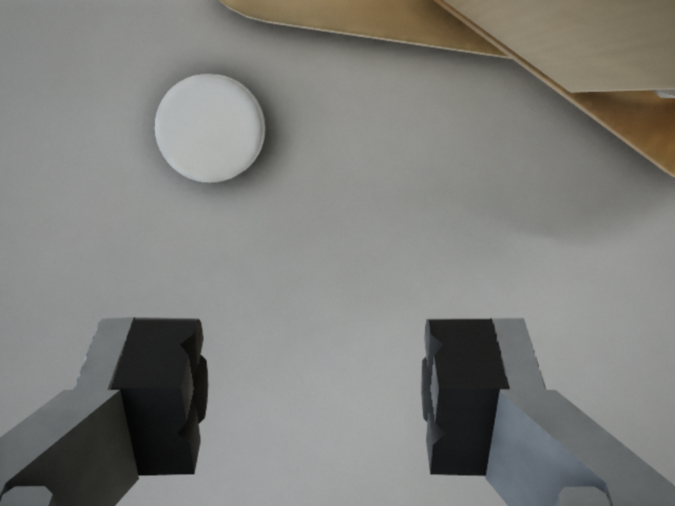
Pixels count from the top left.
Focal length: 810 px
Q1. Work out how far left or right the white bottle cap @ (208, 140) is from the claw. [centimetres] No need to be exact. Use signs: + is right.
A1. -3

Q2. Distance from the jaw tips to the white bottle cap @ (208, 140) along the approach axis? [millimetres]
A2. 96

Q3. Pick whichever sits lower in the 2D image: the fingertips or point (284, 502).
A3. point (284, 502)

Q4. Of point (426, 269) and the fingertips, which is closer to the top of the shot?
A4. point (426, 269)

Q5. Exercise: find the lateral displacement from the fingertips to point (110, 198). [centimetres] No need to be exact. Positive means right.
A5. -6

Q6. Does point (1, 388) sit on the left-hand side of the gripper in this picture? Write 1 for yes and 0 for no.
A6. 1

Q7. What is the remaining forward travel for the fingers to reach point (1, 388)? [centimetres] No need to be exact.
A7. 7

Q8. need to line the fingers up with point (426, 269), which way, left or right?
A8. right

